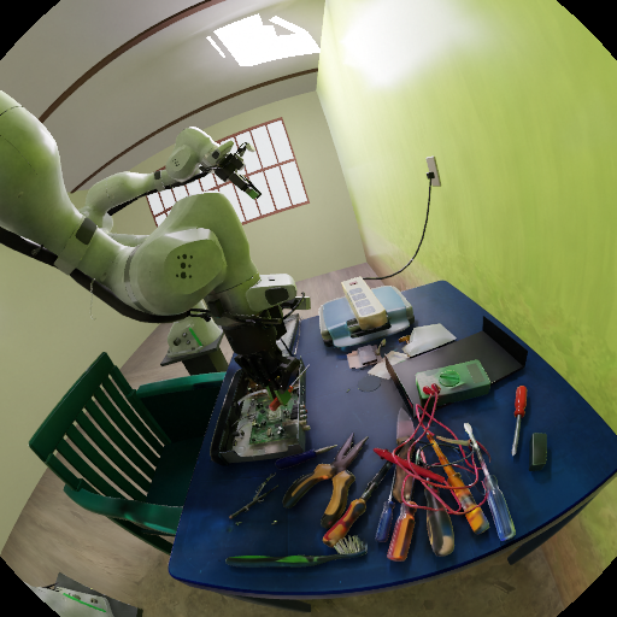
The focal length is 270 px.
Operator: Estimate depth: the flat white packet @ (422, 340). (in centimeters) Format: JSON
Robot: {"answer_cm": 56.6}
Operator: Tell me the distance from the viewpoint to the translucent handled screwdriver @ (500, 513). (in centimeters) Format: JSON
Robot: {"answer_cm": 20.0}
Operator: Tell me by how much the surface at (131, 489) is farther from the camera than the wood handled knife @ (404, 429). (in centimeters) Format: JSON
Robot: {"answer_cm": 20.2}
Operator: Which one is closer up, the surface at (111, 248) or the surface at (83, 211)? Format: JSON
Robot: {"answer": "surface at (111, 248)"}
